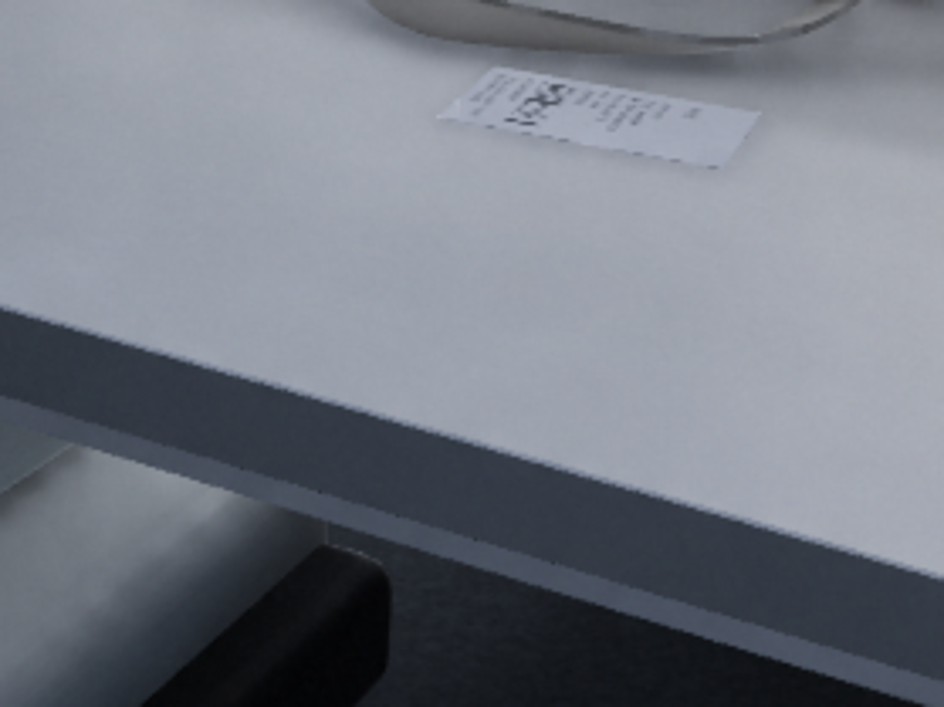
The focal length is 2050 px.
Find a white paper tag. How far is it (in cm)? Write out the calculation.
Pixel: (587, 109)
Endpoints: (463, 92), (743, 141)
Size in pixels = √((743 - 463)² + (141 - 92)²) = 284 px
Physical size ≈ 9.1 cm
Depth = focal length × physical size / size in pixels = 2050 × 9.1 / 284 = 65.7 cm
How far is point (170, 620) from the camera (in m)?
1.33
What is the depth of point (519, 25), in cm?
68.4
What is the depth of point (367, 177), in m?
0.58
